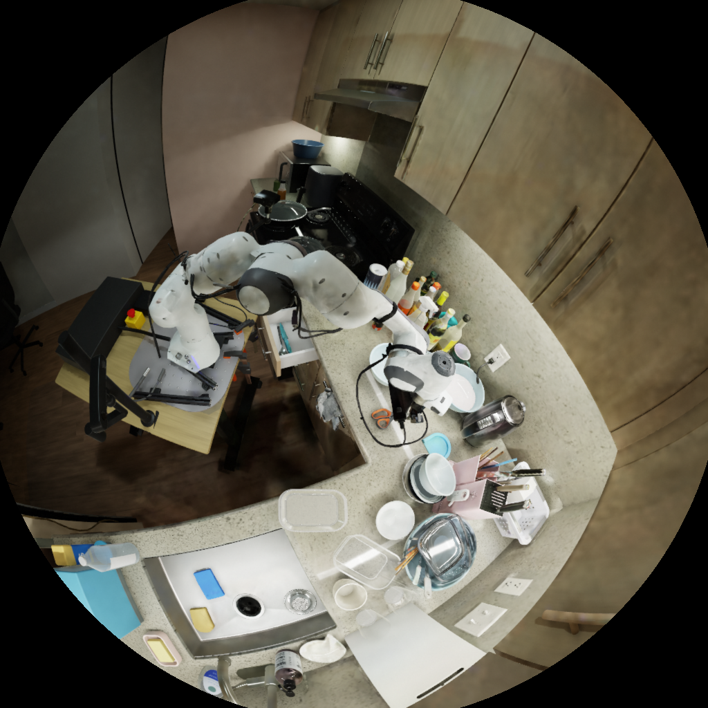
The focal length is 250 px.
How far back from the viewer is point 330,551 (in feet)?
1.980

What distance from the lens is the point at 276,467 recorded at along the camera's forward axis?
145.5 centimetres

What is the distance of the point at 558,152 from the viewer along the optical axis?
294 millimetres

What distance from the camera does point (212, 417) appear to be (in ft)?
2.545

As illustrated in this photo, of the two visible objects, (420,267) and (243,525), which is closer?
(243,525)

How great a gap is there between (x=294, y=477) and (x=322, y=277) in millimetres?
1390

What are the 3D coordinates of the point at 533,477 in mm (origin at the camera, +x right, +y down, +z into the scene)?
(704, 484, 743)

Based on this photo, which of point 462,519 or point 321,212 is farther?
point 321,212

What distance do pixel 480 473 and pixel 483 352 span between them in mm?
505

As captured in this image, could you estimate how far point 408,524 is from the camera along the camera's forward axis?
660 millimetres

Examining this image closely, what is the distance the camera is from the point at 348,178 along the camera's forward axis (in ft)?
4.445

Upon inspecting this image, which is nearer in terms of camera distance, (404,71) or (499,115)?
(499,115)

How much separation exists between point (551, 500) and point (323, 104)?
236.7 centimetres

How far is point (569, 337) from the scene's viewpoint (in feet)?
1.397

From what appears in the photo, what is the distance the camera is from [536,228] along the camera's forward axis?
425mm

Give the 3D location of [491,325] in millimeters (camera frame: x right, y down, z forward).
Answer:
(555, -116, 924)

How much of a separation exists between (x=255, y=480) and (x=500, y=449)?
1381 mm
